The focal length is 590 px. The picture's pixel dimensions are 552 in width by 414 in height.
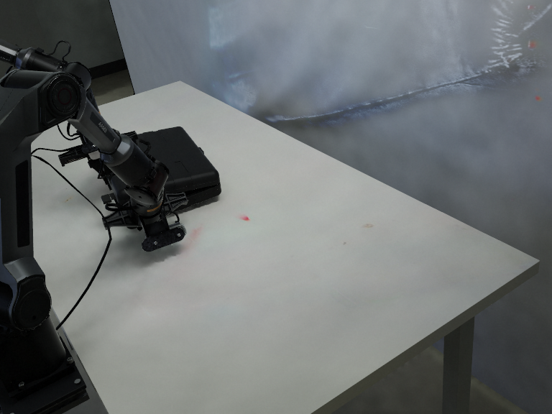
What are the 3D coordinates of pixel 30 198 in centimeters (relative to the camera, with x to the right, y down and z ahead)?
(-32.7, -1.2, 79.0)

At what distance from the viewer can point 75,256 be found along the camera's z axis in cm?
116.1

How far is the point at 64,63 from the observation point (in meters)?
1.130

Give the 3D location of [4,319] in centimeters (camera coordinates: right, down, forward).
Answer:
(-35.9, 14.9, 78.4)

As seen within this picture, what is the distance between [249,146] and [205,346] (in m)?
0.697

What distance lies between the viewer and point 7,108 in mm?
751

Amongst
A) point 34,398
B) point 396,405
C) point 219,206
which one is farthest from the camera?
point 396,405

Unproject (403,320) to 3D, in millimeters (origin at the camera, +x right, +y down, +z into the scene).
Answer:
(193, 172, 895)

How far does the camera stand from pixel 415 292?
0.945 metres

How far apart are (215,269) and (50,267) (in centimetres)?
33.4

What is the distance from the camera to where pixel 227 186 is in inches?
52.29

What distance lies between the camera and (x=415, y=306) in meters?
0.918

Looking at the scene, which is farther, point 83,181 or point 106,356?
point 83,181

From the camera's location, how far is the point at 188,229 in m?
1.194

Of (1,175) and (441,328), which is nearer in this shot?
(1,175)

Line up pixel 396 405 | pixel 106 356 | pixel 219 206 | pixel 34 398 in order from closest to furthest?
pixel 34 398, pixel 106 356, pixel 219 206, pixel 396 405

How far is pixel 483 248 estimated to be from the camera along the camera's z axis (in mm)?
1021

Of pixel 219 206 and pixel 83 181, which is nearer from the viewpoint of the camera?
pixel 219 206

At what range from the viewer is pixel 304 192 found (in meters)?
1.263

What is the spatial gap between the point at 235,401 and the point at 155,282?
324 millimetres

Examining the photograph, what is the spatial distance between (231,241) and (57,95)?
46.9 centimetres

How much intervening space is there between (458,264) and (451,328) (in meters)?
0.136

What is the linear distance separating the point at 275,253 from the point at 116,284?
0.957 feet
